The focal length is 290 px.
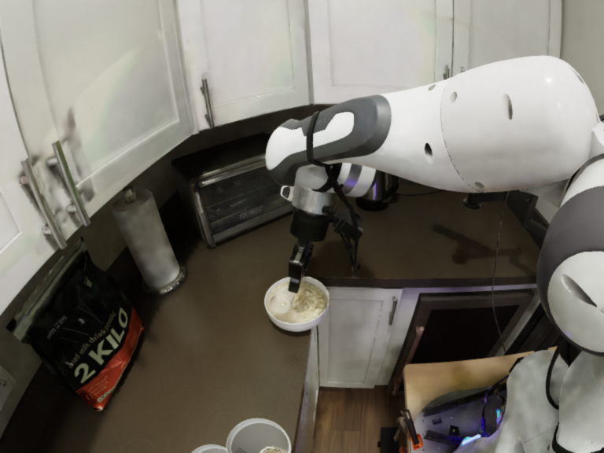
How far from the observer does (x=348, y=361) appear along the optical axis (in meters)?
1.163

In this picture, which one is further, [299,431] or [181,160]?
[181,160]

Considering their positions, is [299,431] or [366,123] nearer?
[366,123]

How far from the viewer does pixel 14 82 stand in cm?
20.6

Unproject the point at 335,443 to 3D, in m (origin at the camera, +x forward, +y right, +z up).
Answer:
(1.175, 0.165, -1.070)

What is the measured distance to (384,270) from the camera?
877 mm

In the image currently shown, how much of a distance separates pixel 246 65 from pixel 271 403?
846 mm

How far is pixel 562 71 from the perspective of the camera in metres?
0.116

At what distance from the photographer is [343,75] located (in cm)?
84.0

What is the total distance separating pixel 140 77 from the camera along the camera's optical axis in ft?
1.553

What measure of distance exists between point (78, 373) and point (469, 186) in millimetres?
749

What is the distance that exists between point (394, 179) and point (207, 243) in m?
0.728

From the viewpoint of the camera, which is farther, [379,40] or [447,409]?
[379,40]

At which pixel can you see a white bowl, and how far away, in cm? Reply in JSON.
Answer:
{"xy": [288, 325], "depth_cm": 66.0}

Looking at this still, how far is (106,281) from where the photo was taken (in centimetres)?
59.3

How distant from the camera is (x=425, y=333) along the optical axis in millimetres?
1004

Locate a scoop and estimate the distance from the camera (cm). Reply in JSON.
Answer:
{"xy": [279, 296], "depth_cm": 66.4}

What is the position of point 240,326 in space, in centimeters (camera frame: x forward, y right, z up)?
(73.5, -16.3, -26.5)

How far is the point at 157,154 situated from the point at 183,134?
12.4cm

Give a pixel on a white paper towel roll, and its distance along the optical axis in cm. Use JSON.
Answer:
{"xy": [136, 227], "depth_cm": 70.8}
